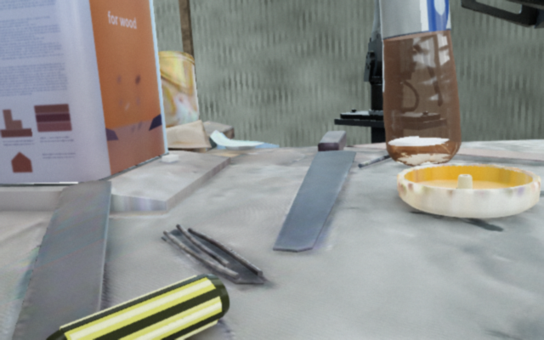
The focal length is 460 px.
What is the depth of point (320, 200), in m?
0.374
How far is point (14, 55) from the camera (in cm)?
40.3
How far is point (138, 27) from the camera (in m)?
0.503
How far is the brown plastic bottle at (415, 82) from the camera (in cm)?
46.0
